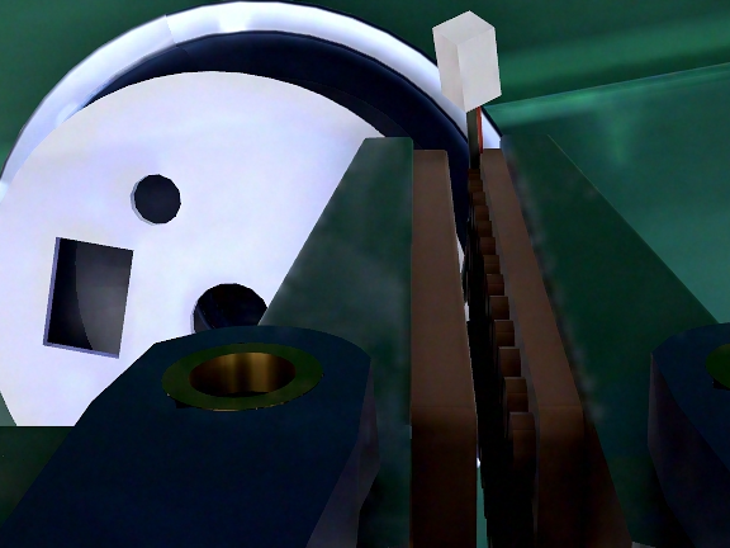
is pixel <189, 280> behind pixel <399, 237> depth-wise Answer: yes
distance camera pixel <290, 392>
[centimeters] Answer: 4.0 cm
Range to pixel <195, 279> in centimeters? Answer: 12.2 cm
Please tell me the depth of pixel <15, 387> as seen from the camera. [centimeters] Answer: 12.5 cm
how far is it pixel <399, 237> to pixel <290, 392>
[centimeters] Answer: 3.3 cm
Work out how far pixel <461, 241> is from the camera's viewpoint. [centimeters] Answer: 14.0 cm
